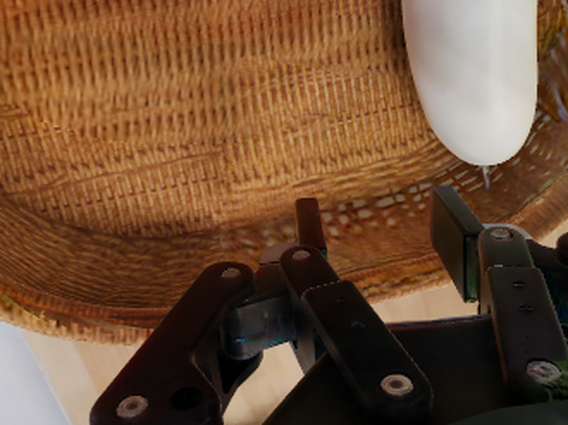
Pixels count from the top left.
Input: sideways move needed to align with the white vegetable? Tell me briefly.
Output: Roughly 0.056 m right.
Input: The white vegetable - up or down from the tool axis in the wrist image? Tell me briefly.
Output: The gripper should go up.
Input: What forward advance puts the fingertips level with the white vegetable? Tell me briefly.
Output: 0.073 m.
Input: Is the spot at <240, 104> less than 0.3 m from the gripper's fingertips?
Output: yep
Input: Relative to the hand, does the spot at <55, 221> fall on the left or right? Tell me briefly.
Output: Left, that's it.
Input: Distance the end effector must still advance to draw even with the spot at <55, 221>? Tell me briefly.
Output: 0.085 m.
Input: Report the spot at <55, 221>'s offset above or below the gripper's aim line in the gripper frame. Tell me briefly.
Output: 0.040 m down in the wrist view.
